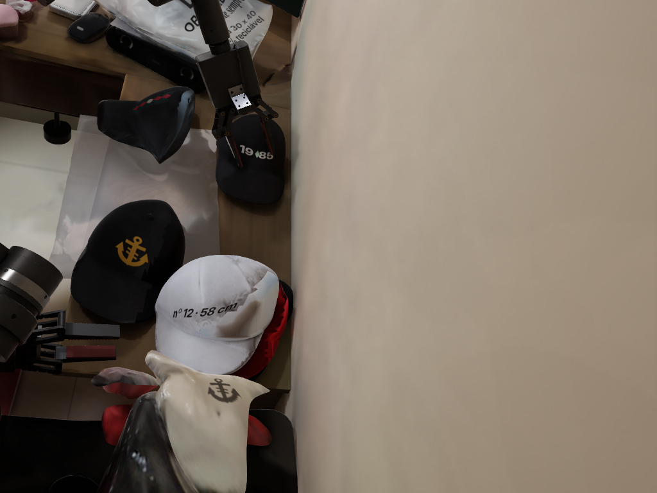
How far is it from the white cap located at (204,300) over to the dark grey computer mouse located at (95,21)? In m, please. about 0.821 m
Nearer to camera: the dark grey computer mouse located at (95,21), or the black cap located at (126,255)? the black cap
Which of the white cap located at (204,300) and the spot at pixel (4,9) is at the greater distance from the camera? the spot at pixel (4,9)
